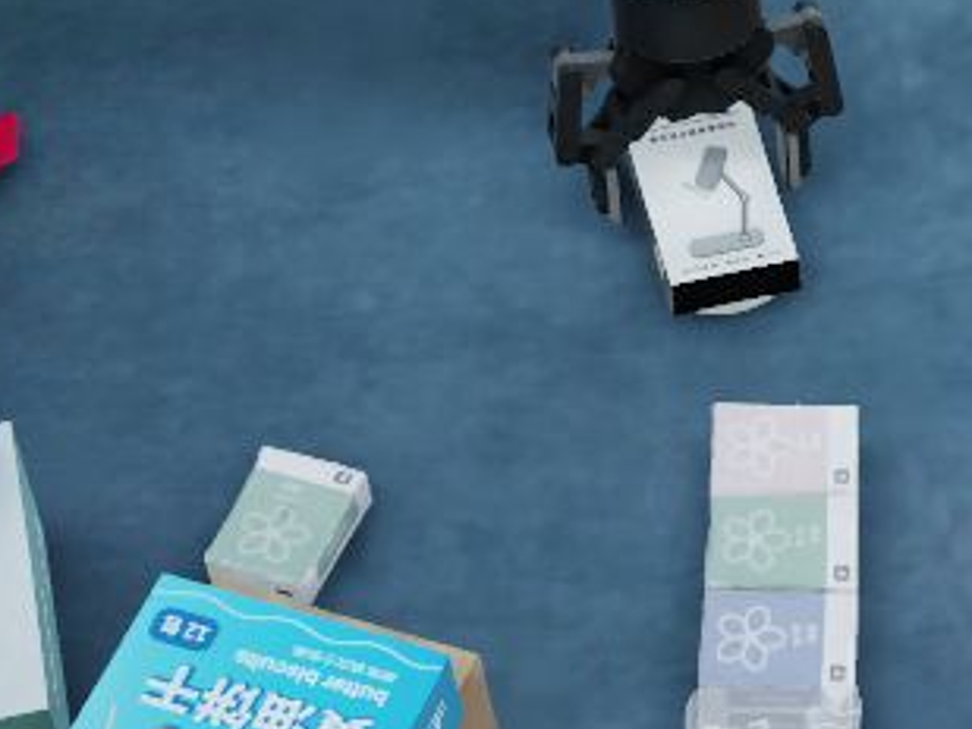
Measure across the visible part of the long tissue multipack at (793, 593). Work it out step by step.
Physical size ≈ 7.0 cm
Edges: (705, 593), (855, 593)
Size in the image = 855 − 705 = 150 px
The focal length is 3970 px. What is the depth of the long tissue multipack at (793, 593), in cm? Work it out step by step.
Depth = focal length × physical size / size in the image = 3970 × 7.0 / 150 = 185.3 cm
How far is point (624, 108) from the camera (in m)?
1.99
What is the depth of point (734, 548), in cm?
187.5
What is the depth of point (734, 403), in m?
1.93
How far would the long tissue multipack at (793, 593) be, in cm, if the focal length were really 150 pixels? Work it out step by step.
Depth = focal length × physical size / size in the image = 150 × 7.0 / 150 = 7.0 cm
